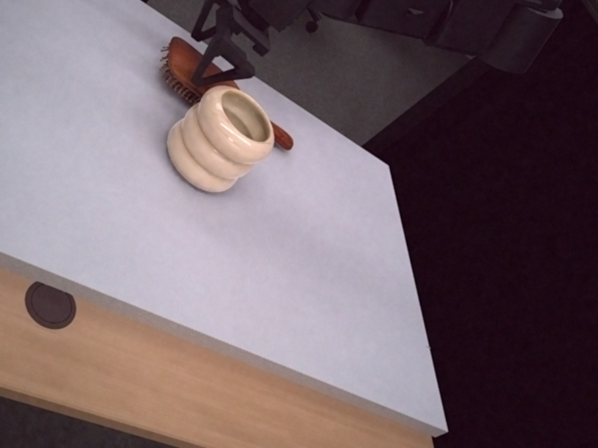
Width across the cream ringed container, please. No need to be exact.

13 centimetres

